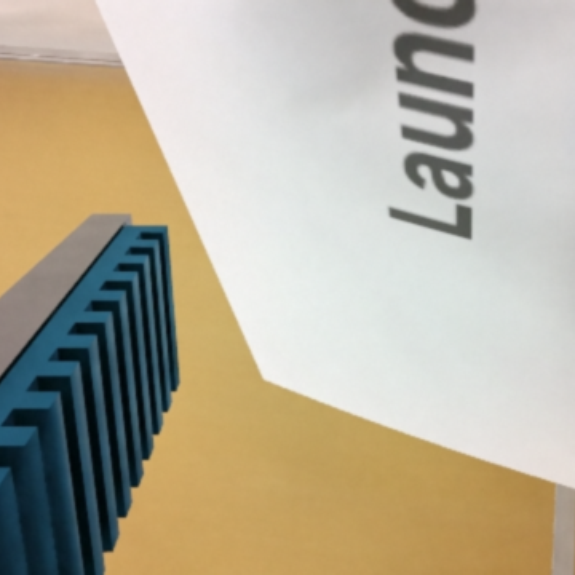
To line the gripper up with the surface at (197, 146), it needs to move 2.2cm left.
To grasp the surface at (452, 363), the jaws have to slide right.
To be in line with the surface at (449, 144), the fingertips should slide 0.7cm right.
Along the tool axis, the surface at (452, 363) sits beyond the tool tip by 4.1cm.
